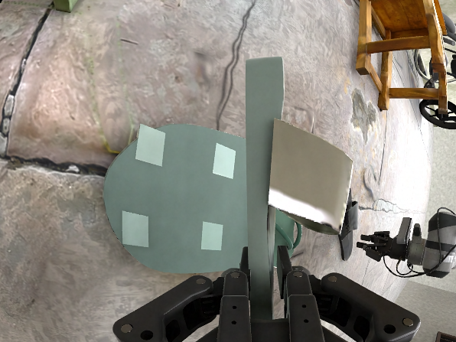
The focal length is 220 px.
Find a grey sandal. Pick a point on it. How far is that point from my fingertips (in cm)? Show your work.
Where the fingertips would meet: at (264, 257), depth ≈ 15.4 cm
Grey sandal: at (282, 154), depth ≈ 12.6 cm
Forward = object depth - fingertip depth = 12.6 - 15.4 = -2.8 cm
Right of the fingertips ≈ 1.0 cm
Down from the fingertips ≈ -7.2 cm
Total distance = sqrt(forward^2 + right^2 + down^2) = sqrt((-2.8)^2 + 1.0^2 + (-7.2)^2) = 7.8 cm
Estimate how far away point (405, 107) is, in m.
1.372
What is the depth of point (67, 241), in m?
0.234
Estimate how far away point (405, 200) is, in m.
1.621
